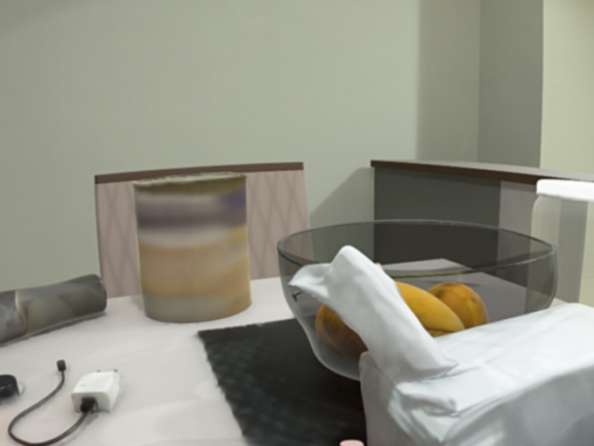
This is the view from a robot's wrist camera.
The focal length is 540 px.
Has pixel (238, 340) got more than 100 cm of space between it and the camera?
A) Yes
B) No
B
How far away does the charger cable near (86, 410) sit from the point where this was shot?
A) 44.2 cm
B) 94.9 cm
A
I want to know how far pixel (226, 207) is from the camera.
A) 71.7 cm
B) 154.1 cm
A
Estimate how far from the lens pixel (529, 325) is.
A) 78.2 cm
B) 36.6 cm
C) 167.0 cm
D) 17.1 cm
B
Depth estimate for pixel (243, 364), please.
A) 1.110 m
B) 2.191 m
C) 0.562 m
C
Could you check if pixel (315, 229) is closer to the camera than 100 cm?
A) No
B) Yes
B
